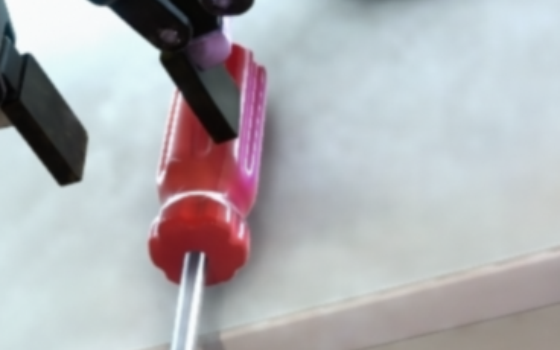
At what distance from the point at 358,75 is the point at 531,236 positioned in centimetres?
10.6

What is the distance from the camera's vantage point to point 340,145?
0.423 meters

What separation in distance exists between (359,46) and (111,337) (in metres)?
0.129

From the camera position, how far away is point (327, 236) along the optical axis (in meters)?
0.394

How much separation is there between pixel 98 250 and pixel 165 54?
8.7cm

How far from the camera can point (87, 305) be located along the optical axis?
1.373 feet

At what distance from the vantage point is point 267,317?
0.381 m

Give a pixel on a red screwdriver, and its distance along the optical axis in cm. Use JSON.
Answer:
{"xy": [219, 206], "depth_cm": 38.4}

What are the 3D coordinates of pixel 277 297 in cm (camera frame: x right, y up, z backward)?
(-0.1, -3.4, -38.5)

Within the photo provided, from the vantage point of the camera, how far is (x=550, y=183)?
372mm

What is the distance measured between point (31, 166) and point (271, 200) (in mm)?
113

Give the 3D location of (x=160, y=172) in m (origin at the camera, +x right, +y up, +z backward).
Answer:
(-0.035, 0.001, -0.409)

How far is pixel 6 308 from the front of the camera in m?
0.435

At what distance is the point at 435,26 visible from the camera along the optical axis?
0.447 metres

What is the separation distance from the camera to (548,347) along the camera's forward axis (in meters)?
0.401
